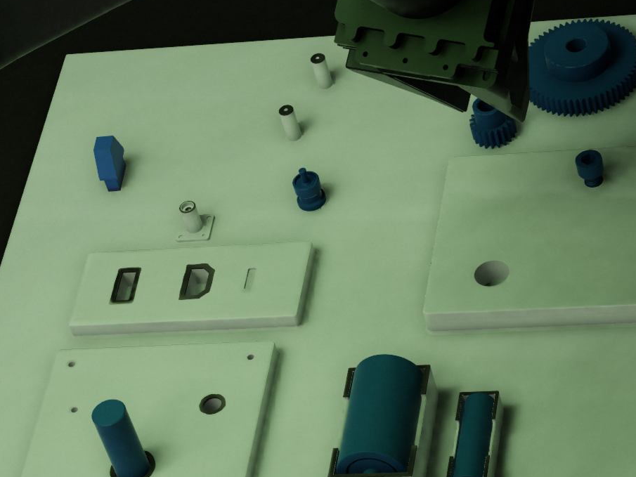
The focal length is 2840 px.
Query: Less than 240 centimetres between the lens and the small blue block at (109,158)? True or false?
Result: true
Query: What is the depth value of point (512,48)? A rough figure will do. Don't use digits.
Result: one hundred twenty-three centimetres
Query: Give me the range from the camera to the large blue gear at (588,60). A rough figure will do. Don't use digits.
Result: one hundred forty-two centimetres
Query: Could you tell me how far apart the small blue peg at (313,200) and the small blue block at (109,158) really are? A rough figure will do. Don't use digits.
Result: eleven centimetres
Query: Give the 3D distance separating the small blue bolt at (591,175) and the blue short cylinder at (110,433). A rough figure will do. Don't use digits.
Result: twenty-six centimetres
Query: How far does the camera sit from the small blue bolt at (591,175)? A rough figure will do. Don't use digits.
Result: one hundred thirty-six centimetres
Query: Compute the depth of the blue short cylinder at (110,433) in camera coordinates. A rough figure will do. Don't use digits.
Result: one hundred twenty-nine centimetres
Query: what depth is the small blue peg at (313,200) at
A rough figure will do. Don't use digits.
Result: one hundred forty-two centimetres
